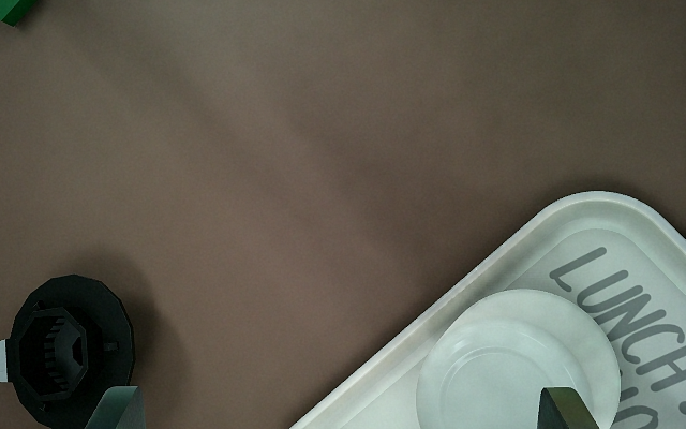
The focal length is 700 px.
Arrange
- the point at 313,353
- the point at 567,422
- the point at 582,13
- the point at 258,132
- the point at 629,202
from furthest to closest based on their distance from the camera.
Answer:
the point at 258,132
the point at 313,353
the point at 582,13
the point at 629,202
the point at 567,422

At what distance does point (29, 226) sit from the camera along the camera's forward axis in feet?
1.355

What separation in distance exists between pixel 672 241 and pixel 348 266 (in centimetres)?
14.4

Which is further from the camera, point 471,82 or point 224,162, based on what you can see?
point 224,162

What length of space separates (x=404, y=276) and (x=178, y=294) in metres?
0.125

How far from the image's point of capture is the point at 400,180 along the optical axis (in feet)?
1.101

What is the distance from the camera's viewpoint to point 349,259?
34.1 cm

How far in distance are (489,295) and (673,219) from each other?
3.27 inches

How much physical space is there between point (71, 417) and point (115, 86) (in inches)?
7.22

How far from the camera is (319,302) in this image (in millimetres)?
344

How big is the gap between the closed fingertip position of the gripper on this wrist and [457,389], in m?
0.086

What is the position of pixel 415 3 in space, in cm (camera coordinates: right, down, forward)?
(3.6, -10.3, 34.2)

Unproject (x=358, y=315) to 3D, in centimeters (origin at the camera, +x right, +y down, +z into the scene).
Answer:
(0.7, 4.9, 33.6)

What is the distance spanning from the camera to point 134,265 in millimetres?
384

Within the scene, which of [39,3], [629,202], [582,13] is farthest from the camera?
[39,3]

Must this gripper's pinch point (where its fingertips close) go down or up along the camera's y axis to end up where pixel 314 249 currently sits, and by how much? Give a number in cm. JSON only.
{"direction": "up", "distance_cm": 2.4}

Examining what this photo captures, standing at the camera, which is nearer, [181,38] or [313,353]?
[313,353]

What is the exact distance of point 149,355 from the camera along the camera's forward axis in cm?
37.5

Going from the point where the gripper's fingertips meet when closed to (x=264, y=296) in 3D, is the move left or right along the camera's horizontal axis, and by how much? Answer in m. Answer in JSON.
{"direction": "left", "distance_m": 0.039}

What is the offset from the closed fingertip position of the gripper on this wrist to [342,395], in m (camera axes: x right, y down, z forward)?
(0.001, 0.042, 0.165)

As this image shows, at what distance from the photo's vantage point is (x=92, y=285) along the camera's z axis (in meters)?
0.357

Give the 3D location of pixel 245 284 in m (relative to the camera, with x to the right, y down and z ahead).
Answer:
(-0.050, 0.036, 0.359)

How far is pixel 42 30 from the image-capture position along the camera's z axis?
1.395 feet

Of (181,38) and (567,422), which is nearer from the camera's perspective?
(567,422)

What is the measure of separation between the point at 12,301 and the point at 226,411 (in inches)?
6.11

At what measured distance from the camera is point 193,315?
368 mm

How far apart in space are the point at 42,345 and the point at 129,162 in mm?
109
